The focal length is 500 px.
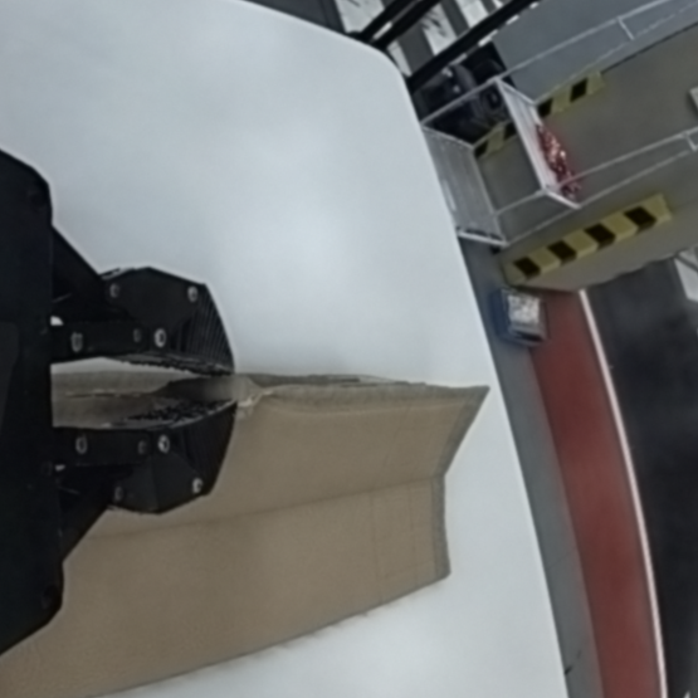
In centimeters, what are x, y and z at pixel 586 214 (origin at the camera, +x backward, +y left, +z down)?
(-182.3, -95.6, -57.4)

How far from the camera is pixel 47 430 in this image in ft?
0.245

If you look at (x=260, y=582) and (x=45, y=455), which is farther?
(x=260, y=582)

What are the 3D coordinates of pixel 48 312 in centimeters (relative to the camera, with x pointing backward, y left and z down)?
(-7.6, 5.3, -0.8)

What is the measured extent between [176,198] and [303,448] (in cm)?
19.3

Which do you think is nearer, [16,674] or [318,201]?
[16,674]

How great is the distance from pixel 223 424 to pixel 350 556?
0.158 meters

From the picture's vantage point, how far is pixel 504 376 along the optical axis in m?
1.908

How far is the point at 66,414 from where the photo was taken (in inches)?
6.58

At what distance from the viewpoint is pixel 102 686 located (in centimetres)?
18.2

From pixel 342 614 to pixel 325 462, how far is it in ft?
0.342

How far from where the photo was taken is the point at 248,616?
0.241 meters

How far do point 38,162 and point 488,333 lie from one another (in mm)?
1829

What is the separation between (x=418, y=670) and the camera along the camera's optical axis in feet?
1.020

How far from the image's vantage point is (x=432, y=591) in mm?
344

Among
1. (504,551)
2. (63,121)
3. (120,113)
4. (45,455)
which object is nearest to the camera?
(45,455)

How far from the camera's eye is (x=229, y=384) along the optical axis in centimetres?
20.1
